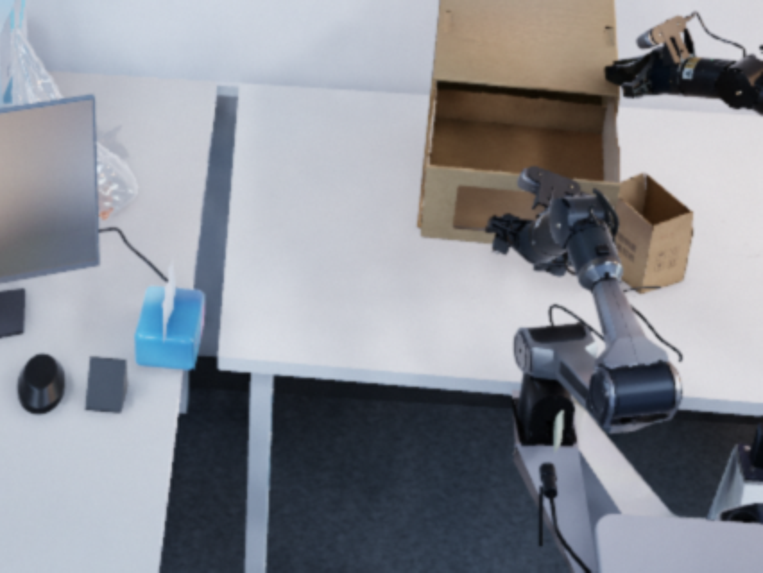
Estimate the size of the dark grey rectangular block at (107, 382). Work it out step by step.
Physical size ≈ 7.3 cm
Edges: (105, 411), (110, 358)
Size in the image = √((110 − 105)² + (411 − 358)²) = 53 px
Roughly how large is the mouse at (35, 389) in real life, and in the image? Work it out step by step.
Physical size ≈ 8.0 cm
Edges: (21, 404), (60, 365)
Size in the image = √((60 − 21)² + (404 − 365)²) = 55 px
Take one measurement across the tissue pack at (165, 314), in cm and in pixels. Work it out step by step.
Physical size ≈ 9.7 cm
Edges: (141, 310), (204, 322)
Size in the image = √((204 − 141)² + (322 − 310)²) = 64 px
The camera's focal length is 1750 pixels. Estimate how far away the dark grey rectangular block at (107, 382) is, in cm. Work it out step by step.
Distance = focal length × physical size / size in the image = 1750 × 7.3 / 53 = 241.0 cm
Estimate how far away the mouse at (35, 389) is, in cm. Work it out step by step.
Distance = focal length × physical size / size in the image = 1750 × 8.0 / 55 = 254.5 cm
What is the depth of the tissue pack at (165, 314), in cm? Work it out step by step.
Distance = focal length × physical size / size in the image = 1750 × 9.7 / 64 = 265.2 cm
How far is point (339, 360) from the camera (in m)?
2.512
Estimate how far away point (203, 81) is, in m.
3.101
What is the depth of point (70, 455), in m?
2.334
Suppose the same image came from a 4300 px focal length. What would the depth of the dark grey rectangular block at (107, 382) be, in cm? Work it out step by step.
Distance = focal length × physical size / size in the image = 4300 × 7.3 / 53 = 592.3 cm
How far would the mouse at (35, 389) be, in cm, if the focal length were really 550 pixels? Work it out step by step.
Distance = focal length × physical size / size in the image = 550 × 8.0 / 55 = 80.0 cm
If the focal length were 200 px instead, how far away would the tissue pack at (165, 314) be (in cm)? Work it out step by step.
Distance = focal length × physical size / size in the image = 200 × 9.7 / 64 = 30.3 cm
